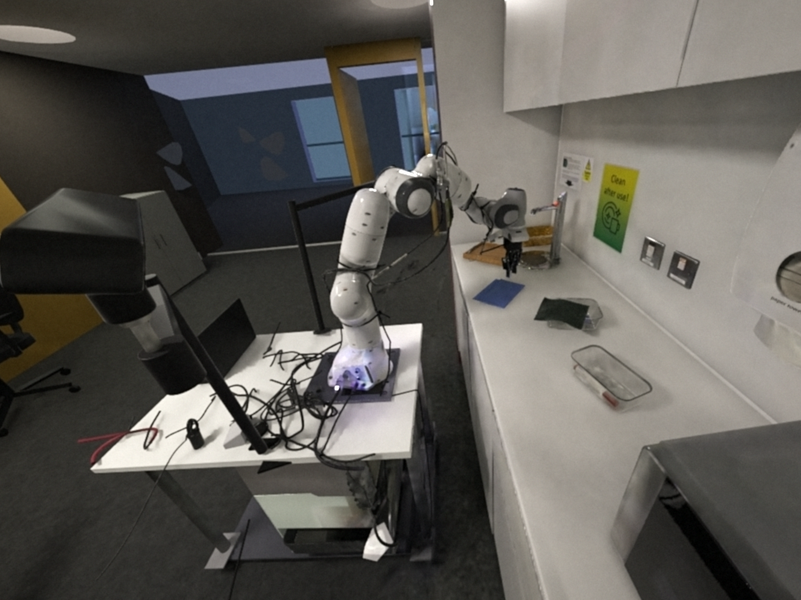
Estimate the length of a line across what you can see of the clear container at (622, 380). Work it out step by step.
Physical span ≈ 10.8 cm
Opposite edges: (593, 391), (621, 361)
Span in the image = √((621 − 593)² + (391 − 361)²) = 41 px
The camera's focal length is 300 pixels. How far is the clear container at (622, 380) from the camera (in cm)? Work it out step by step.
Depth = focal length × physical span / span in the image = 300 × 10.8 / 41 = 79.0 cm
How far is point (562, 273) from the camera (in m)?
1.296
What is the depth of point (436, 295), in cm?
299.7
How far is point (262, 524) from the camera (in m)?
1.291
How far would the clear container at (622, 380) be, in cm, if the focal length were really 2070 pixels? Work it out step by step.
Depth = focal length × physical span / span in the image = 2070 × 10.8 / 41 = 545.3 cm
